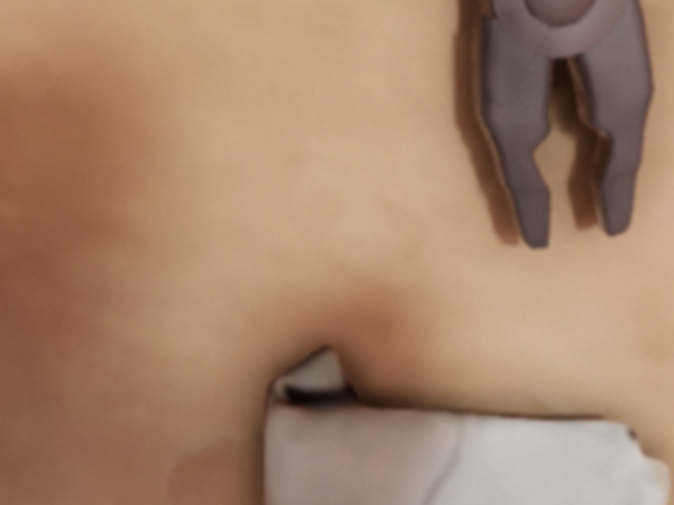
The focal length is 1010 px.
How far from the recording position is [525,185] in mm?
206

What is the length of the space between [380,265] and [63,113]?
0.248 ft

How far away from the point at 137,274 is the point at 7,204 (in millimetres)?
31

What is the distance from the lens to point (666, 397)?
0.242m

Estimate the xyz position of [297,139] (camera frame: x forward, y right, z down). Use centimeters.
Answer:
(21.3, -0.8, -2.4)

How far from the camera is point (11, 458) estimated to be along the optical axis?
231 mm

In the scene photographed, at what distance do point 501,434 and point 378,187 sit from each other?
0.210 ft

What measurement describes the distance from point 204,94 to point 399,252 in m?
0.055

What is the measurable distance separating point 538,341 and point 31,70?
12.7cm

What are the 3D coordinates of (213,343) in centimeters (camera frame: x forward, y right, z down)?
(22.6, -2.8, 2.0)

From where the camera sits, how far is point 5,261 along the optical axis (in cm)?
21.5

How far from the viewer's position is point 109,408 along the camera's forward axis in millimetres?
229

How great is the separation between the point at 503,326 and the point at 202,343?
69 millimetres

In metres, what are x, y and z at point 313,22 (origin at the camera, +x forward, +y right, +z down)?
(0.205, -0.005, -0.047)

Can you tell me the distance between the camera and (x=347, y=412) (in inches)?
8.97

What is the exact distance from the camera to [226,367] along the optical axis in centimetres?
22.9

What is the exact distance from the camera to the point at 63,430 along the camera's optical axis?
9.05 inches

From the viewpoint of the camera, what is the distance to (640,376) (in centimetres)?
24.0
